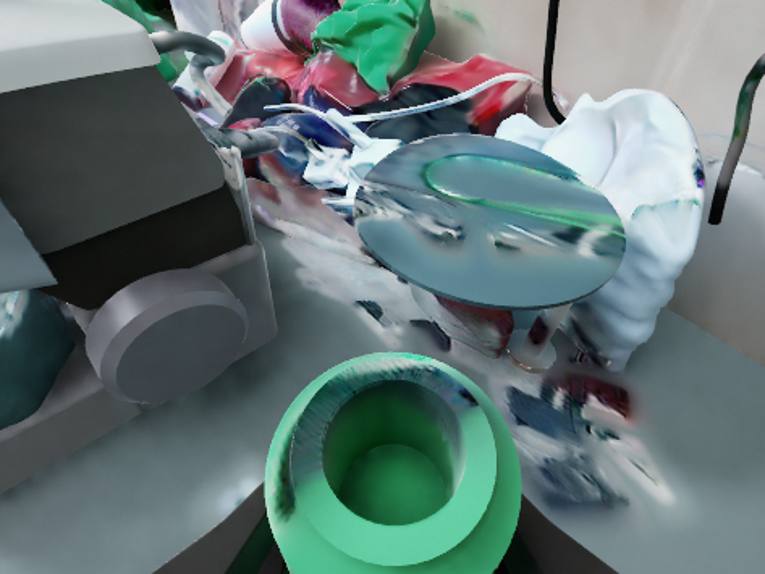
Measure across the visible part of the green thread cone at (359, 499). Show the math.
Physical size ≈ 3.4 cm
Endpoints: (268, 454), (497, 567)
Size in the image = √((497 - 268)² + (567 - 454)²) = 255 px
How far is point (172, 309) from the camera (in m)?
0.191
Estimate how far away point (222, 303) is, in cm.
21.0
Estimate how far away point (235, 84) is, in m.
0.549
